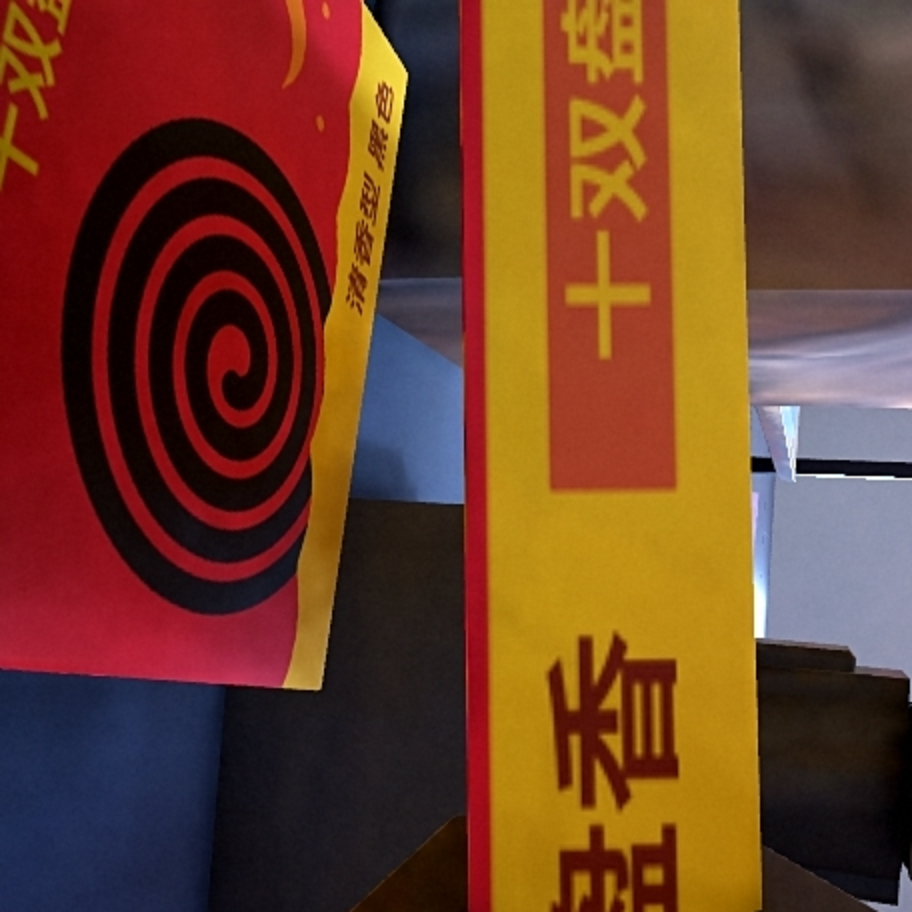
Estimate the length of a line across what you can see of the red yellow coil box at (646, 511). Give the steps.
True size ≈ 2.3 cm
Edges: (464, 513), (751, 510)
Apparent size = sqrt((751 - 464)^2 + (513 - 510)^2) = 287 px
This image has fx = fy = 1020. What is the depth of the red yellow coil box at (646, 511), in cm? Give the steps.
Depth = focal length * true size / apparent size = 1020 * 2.3 / 287 = 8.2 cm
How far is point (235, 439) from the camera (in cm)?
16.2
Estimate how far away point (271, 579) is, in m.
0.175
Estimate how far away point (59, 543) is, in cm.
12.6
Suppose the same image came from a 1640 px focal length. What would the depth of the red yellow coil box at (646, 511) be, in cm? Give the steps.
Depth = focal length * true size / apparent size = 1640 * 2.3 / 287 = 13.1 cm
